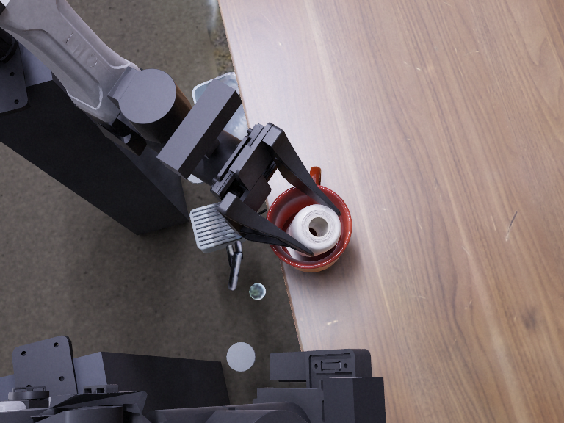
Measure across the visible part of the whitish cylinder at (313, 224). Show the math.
True span ≈ 5.0 cm
Endpoints: (298, 212), (336, 244)
Span in the image = √((336 - 298)² + (244 - 212)²) = 50 px
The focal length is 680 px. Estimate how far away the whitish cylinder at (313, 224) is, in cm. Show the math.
Distance = focal length · true span / span in the image = 680 · 5.0 / 50 = 68.0 cm
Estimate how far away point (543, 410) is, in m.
0.745
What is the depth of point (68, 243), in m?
1.738
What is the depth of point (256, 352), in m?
1.638
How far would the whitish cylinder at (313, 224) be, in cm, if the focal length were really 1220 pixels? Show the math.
Distance = focal length · true span / span in the image = 1220 · 5.0 / 50 = 122.0 cm
